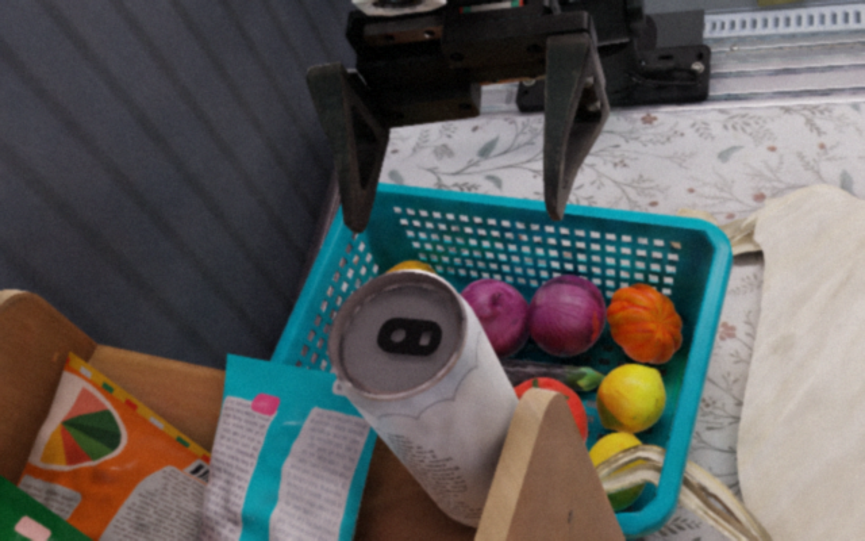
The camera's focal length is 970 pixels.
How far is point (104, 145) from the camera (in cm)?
75.2
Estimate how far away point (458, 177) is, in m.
1.011
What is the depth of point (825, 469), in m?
0.709
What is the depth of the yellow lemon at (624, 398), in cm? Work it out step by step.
True size: about 5.5 cm
Edge pixels: (596, 398), (666, 398)
Apparent size = 666 - 596 = 70 px
Distance from the camera = focal length * true size / apparent size = 970 * 5.5 / 70 = 76.2 cm
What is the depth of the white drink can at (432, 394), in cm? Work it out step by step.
True size: about 5.5 cm
Edge pixels: (381, 438), (490, 346)
Apparent size = sqrt((490 - 381)^2 + (438 - 346)^2) = 143 px
Distance from the camera = focal length * true size / apparent size = 970 * 5.5 / 143 = 37.3 cm
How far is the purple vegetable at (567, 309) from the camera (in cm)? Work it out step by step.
True size: about 7.1 cm
Edge pixels: (567, 274), (567, 355)
Apparent size = 355 - 274 = 81 px
Distance from the camera = focal length * true size / apparent size = 970 * 7.1 / 81 = 85.0 cm
